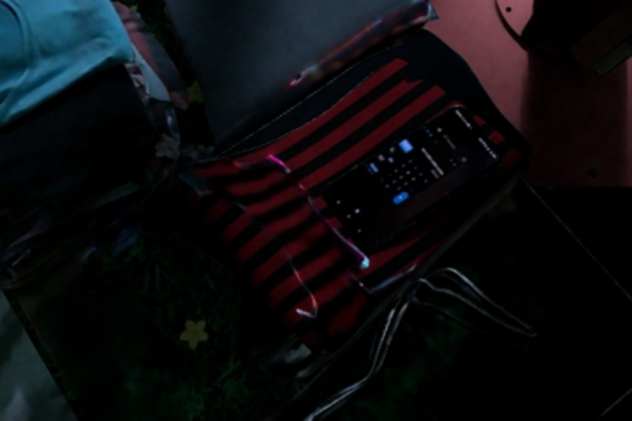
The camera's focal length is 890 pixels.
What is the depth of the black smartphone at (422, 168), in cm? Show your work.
True size ~ 16.7 cm
Edge pixels: (340, 223), (483, 129)
Size in pixels = sqrt((483 - 340)**2 + (223 - 129)**2) = 171 px
Distance from the camera = focal length * true size / size in pixels = 890 * 16.7 / 171 = 86.9 cm
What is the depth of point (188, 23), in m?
0.965
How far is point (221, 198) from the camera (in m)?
0.824
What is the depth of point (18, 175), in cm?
79.6
